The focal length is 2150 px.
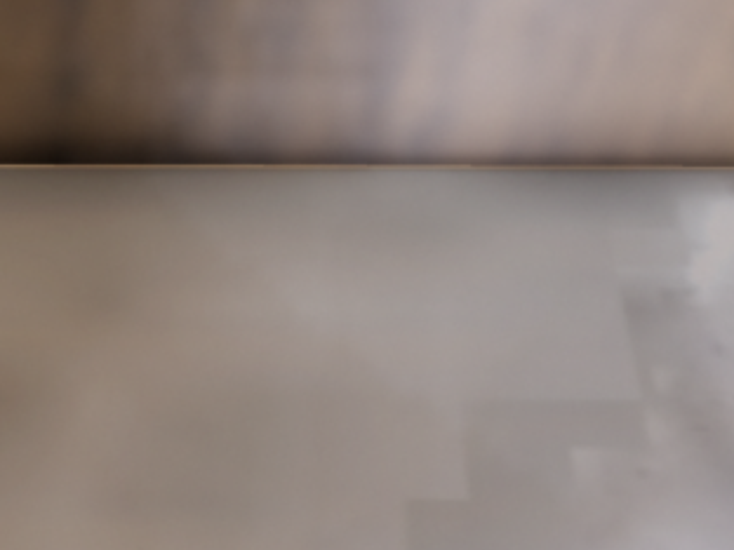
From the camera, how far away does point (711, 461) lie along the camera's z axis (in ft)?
0.34

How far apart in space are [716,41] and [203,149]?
3.1cm

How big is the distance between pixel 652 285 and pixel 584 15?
1.7 cm

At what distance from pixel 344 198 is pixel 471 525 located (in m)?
0.03

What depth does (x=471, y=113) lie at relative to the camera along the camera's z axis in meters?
0.13

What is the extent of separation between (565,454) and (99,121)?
0.125ft

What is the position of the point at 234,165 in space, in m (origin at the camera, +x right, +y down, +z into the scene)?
(-0.008, -0.006, 0.127)

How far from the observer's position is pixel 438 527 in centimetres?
10.0

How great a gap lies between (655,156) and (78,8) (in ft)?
0.12

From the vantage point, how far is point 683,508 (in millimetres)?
101

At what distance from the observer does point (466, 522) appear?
0.10 metres

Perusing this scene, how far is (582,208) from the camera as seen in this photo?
0.12m

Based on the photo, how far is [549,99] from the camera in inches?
4.97

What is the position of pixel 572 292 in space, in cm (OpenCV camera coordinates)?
(1.1, 0.1, 11.6)

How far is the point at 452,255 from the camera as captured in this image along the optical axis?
119mm

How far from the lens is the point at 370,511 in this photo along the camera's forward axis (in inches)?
3.97

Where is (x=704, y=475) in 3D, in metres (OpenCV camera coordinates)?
(0.016, 0.010, 0.103)
